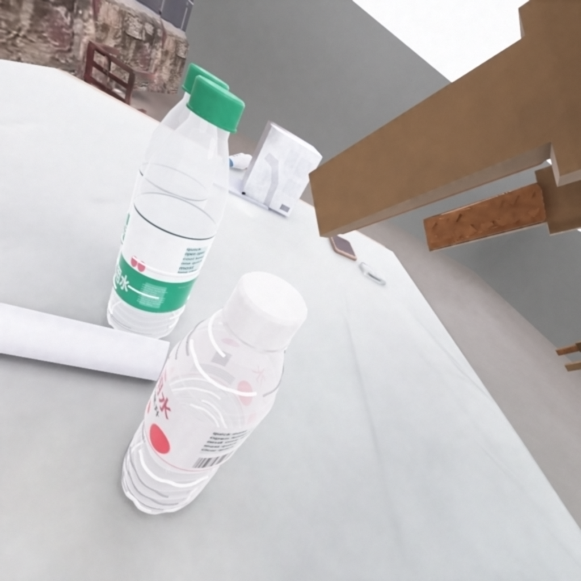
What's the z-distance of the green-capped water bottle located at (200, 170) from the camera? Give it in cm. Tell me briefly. I'd say 19.4 cm.
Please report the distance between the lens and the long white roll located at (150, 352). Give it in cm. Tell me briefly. Looks like 23.6 cm.
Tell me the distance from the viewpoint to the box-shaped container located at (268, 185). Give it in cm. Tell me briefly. That's 72.3 cm.
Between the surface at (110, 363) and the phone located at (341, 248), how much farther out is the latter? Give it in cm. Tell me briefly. Depth difference is 55.8 cm.
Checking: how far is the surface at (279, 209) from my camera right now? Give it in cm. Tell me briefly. 76.3 cm from the camera.
